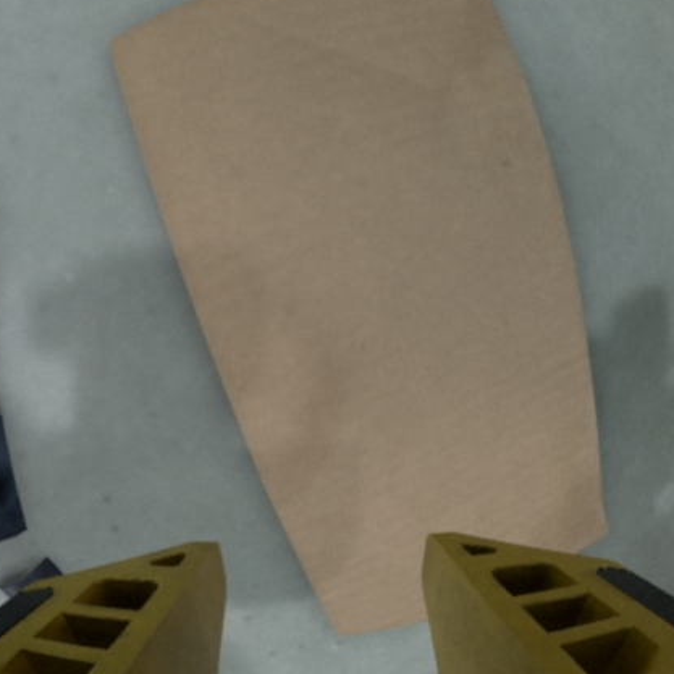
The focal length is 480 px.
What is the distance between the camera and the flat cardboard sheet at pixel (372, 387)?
About 16.1cm
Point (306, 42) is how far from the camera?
About 13.1cm
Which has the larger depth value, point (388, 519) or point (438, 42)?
Point (388, 519)
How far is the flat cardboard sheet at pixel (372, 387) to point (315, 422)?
About 2.2cm
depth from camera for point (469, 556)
About 7.3cm
